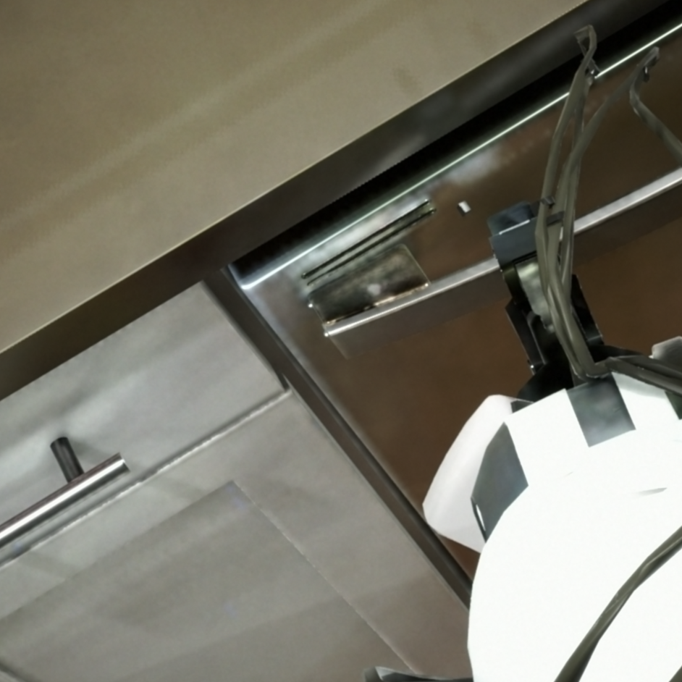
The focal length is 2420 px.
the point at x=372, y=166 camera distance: 1.12 m.
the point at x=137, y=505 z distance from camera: 1.31 m.
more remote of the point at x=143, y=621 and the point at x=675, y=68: The point at x=143, y=621.
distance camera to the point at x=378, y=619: 1.61 m.
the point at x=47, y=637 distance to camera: 1.41 m.
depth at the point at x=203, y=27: 1.13 m.
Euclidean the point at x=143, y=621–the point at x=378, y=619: 0.21 m.
